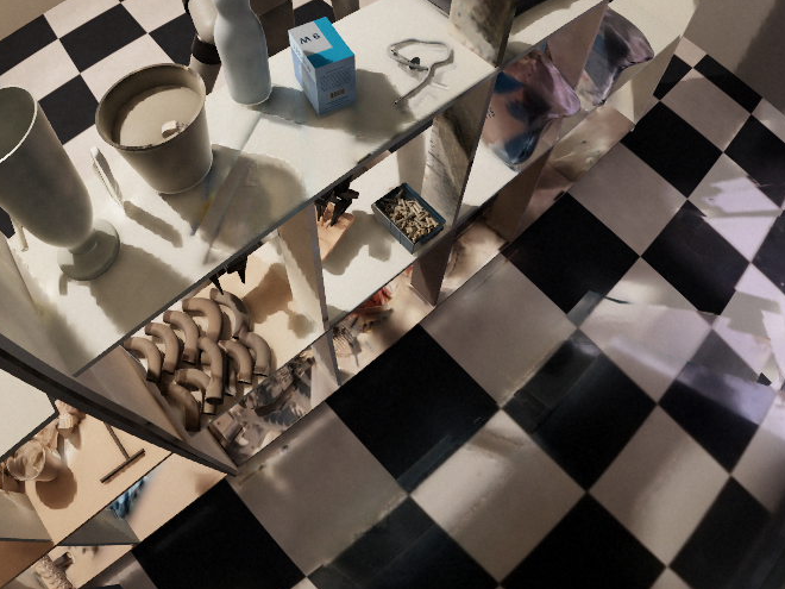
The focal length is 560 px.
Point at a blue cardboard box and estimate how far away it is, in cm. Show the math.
Position in the image: (331, 79)
Edges: (309, 22), (341, 108)
Size in the image = sqrt((341 - 309)^2 + (108 - 22)^2) = 92 px
Actual size ≈ 15.0 cm
Depth = focal length * actual size / size in the image = 560 * 15.0 / 92 = 91.3 cm
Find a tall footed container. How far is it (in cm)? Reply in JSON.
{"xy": [23, 141], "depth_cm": 50.1}
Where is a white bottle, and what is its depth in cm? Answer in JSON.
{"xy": [232, 38], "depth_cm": 77.6}
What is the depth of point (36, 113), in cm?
52.0
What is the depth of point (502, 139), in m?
1.501
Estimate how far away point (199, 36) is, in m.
1.167
